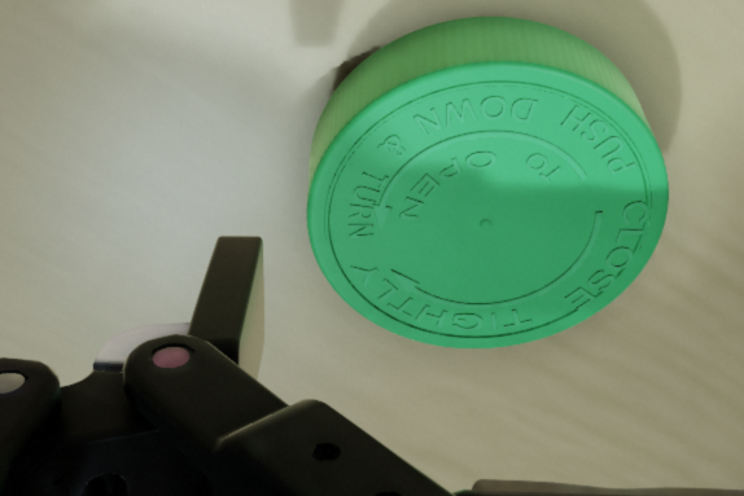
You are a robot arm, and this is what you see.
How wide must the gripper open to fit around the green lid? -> 0.067 metres
